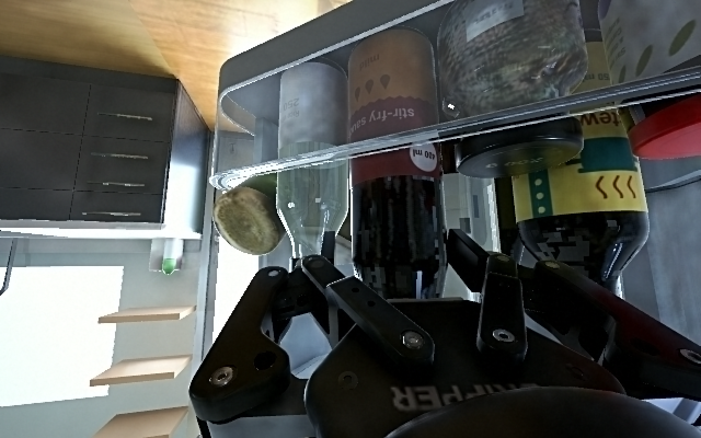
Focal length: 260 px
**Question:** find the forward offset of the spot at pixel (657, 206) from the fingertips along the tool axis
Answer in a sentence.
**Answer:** The axial distance from the jaws to the spot at pixel (657, 206) is 4.3 centimetres.

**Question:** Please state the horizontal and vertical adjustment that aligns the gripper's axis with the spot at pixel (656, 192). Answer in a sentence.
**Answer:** The sideways and vertical offset from the gripper's axis to the spot at pixel (656, 192) is 23.6 centimetres right and 1.7 centimetres up.

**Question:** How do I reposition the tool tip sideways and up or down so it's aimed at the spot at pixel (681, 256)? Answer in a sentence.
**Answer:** The horizontal and vertical correction to target the spot at pixel (681, 256) is 23.8 centimetres right and 2.8 centimetres down.

